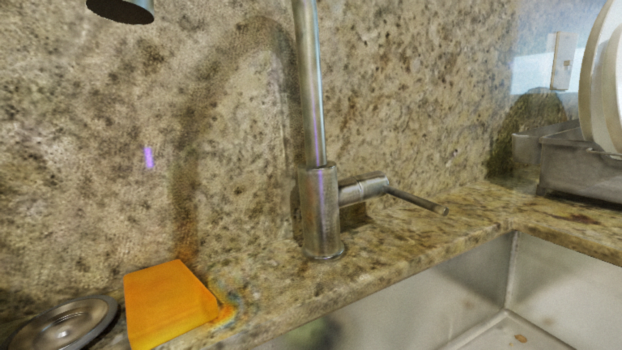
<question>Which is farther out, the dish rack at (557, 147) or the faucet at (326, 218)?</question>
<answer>That would be the dish rack.</answer>
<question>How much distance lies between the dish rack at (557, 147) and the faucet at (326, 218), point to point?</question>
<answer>Close to 36.9 centimeters.</answer>
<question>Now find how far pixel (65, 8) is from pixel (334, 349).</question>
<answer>It comes to 39.1 centimeters.</answer>
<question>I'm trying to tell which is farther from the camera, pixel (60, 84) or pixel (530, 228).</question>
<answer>I'd go with pixel (530, 228).</answer>
